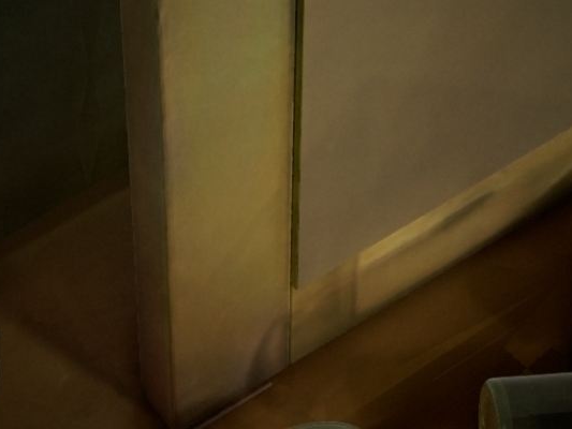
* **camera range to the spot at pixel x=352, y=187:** 845 millimeters.
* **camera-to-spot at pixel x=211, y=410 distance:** 892 millimeters.
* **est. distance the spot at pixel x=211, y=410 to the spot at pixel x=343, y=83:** 142 millimeters.
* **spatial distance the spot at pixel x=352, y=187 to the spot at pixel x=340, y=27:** 79 millimeters.
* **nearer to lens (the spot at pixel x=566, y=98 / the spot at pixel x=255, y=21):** The spot at pixel x=255, y=21.
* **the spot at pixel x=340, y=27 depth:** 780 millimeters.
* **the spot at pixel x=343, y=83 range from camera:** 802 millimeters.
